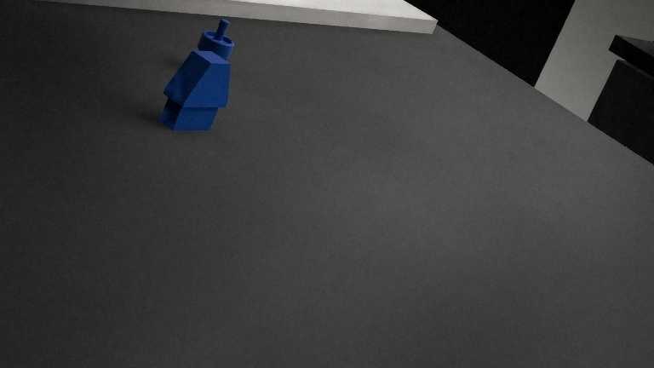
Estimate the distance from the camera to the spot at (372, 269). [m] No need to be exact.
Answer: The camera is 0.45 m from the spot at (372, 269).
Between the spot at (484, 327) and the spot at (626, 165), what's the distance, in m? No need to be exact.
Answer: roughly 0.26 m
Taking depth into account, what's the distance between the spot at (433, 73) and the spot at (197, 26), in m? No need to be exact.
Answer: Somewhere around 0.13 m.
What's the distance to the spot at (84, 338) from the camera position, in m? No need to be exact.
Answer: I'd estimate 0.35 m.
